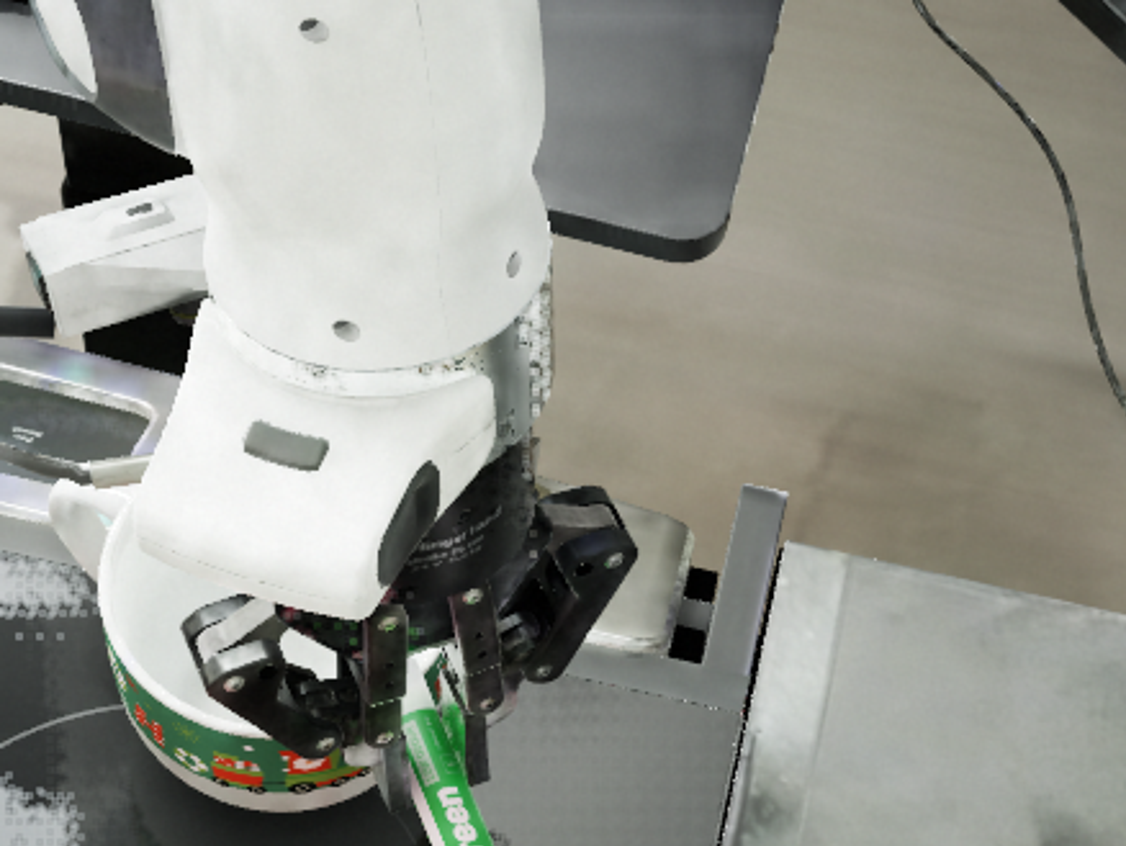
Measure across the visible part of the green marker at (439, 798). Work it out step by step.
Physical size: about 1.8 cm
Edges: (416, 808), (469, 787)
Size in the image = sqrt((469 - 416)^2 + (808 - 787)^2) = 57 px
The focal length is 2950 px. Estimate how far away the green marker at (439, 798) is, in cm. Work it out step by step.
Distance = focal length * physical size / size in the image = 2950 * 1.8 / 57 = 93.2 cm
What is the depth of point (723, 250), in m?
2.337
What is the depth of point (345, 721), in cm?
88.1
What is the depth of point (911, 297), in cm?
233.1
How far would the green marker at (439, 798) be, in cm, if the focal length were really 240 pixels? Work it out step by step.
Distance = focal length * physical size / size in the image = 240 * 1.8 / 57 = 7.6 cm
